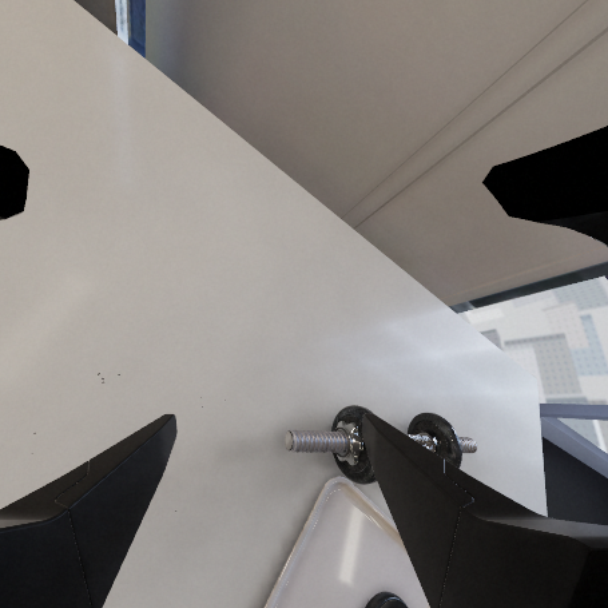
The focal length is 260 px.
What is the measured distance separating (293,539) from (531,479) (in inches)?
23.89

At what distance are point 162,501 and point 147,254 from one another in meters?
0.286

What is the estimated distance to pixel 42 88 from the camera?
0.305 meters

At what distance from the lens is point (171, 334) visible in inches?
11.85

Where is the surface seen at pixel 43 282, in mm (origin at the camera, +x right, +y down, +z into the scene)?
(-285, -21, 245)

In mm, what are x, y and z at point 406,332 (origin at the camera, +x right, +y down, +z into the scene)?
(191, 64, 549)

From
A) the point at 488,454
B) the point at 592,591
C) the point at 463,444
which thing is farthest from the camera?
the point at 488,454

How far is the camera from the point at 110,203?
1.012ft

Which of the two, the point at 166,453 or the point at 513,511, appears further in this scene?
the point at 166,453

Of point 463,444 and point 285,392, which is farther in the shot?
point 463,444

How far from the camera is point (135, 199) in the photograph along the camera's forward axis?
32.8 cm

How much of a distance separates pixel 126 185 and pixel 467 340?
735 mm

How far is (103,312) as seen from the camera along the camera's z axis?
26.8 cm

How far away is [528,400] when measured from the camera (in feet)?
2.386

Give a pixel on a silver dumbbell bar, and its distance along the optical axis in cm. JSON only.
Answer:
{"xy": [320, 444], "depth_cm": 30.4}

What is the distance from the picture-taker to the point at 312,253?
1.556ft

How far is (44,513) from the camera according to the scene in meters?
0.047

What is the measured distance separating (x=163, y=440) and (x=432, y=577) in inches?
3.60
